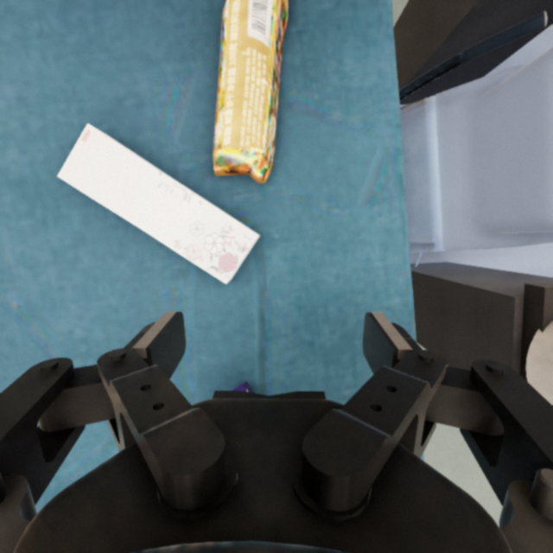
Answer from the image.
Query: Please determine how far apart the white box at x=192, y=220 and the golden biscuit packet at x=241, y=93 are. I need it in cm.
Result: The golden biscuit packet at x=241, y=93 lies at a distance from the white box at x=192, y=220 of about 12.7 cm.
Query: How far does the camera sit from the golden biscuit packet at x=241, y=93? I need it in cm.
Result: From where the picture was taken, the golden biscuit packet at x=241, y=93 is about 28.8 cm away.
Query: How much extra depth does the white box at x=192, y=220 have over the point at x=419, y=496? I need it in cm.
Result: The depth of the white box at x=192, y=220 exceeds that of the point at x=419, y=496 by 24.4 cm.
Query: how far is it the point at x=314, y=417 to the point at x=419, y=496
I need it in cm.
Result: A string stretched from the point at x=314, y=417 to the point at x=419, y=496 would measure 2.6 cm.
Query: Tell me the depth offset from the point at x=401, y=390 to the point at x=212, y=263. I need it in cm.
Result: The point at x=212, y=263 is more remote from the camera than the point at x=401, y=390 by 22.9 cm.
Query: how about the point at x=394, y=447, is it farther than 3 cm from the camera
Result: Yes
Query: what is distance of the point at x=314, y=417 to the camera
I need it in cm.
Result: From the viewpoint of this photo, the point at x=314, y=417 is 7.6 cm away.
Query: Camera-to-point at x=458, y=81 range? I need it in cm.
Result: Seen from the camera, the point at x=458, y=81 lies at a depth of 59.4 cm.
